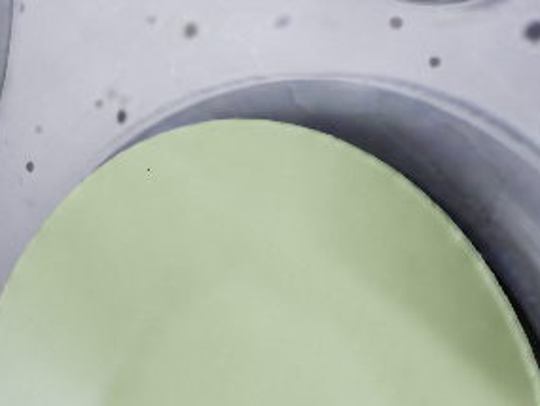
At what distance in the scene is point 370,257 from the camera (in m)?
0.153

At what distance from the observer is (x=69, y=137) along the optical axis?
0.223m

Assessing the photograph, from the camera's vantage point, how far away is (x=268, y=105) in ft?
0.601

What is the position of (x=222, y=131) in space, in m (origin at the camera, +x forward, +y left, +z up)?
(0.164, 0.006, 0.009)

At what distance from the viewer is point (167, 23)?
8.29 inches

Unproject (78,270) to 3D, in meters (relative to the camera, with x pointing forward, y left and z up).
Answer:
(0.183, 0.029, -0.010)

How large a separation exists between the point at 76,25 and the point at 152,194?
0.062 metres

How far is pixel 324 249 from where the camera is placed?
0.159m

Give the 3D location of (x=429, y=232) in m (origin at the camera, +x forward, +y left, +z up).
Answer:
(0.144, -0.018, -0.003)

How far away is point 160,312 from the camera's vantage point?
0.179 metres

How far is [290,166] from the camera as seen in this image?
0.159m

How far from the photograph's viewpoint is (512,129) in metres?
0.170

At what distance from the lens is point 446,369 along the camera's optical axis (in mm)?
145

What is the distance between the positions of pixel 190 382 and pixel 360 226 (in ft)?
0.125
